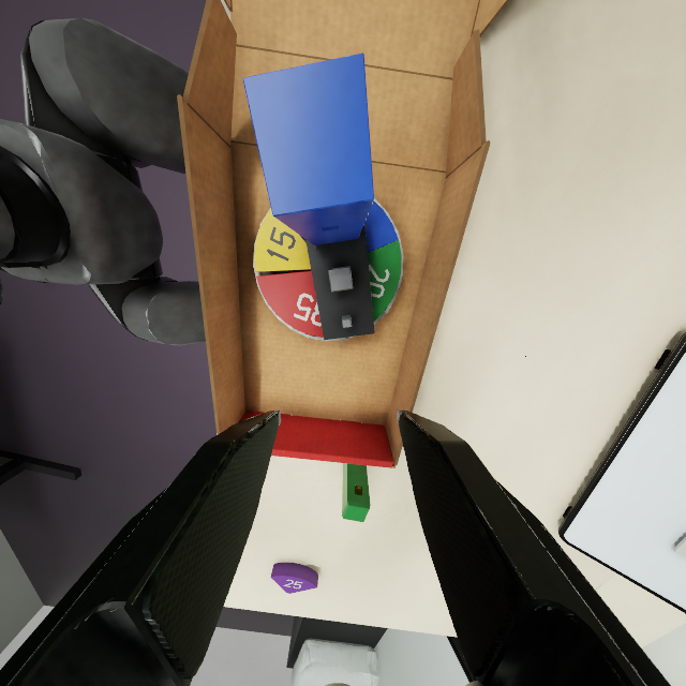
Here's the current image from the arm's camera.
L/R of the purple slice at pixel 292,576 w.r.t. gripper = left
L/R of the green bar at pixel 358,508 w.r.t. gripper = right
L/R of point 604,21 w.r.t. gripper = right
L/R of point 214,2 w.r.t. gripper = left
the green bar at pixel 358,508 vertical misalignment, end effector frame = 15.1 centimeters down
the purple slice at pixel 292,576 offset from the jaw tips along pointing direction = 10.8 centimeters
point 338,527 in-plane TCP correction = 0.5 centimeters to the left, 29.0 centimeters down
